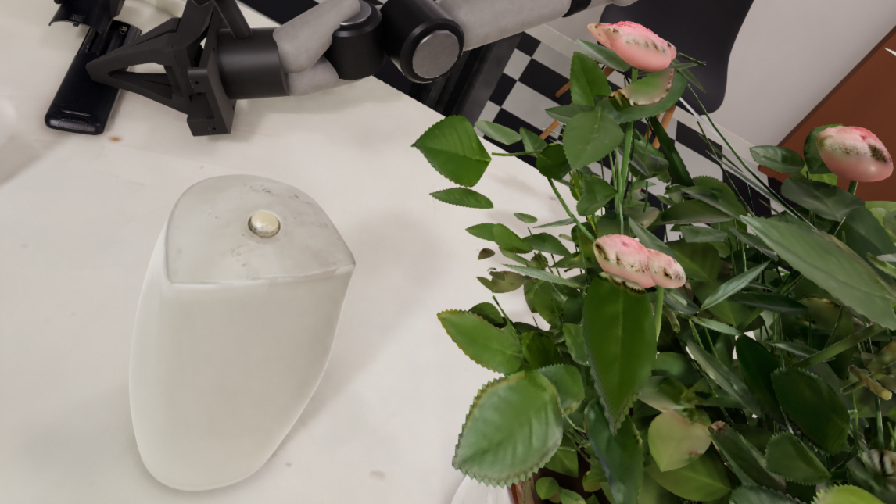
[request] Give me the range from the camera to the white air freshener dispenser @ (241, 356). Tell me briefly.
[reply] About 9.0 inches from the camera.
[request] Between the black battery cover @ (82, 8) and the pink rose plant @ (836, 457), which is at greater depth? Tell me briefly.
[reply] I think the black battery cover.
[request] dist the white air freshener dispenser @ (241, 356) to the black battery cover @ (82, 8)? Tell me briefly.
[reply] Roughly 16.2 inches in a straight line.
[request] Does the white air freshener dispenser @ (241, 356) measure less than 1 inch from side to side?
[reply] Nope
